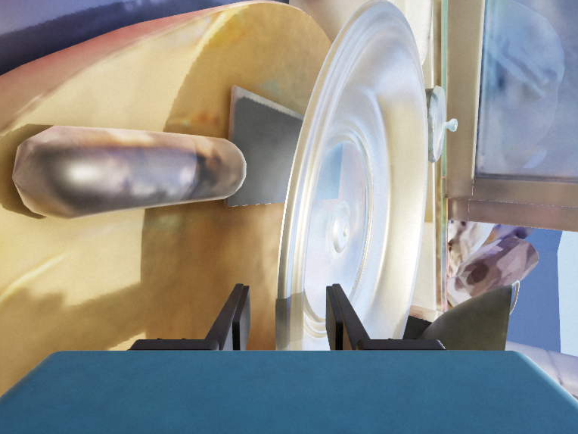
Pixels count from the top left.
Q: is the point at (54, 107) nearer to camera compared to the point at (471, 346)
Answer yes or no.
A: Yes.
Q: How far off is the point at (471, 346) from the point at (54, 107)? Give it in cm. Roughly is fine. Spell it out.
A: Forty-two centimetres.
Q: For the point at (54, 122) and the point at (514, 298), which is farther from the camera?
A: The point at (514, 298).
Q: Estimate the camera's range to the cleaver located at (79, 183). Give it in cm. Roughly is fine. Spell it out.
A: Thirteen centimetres.
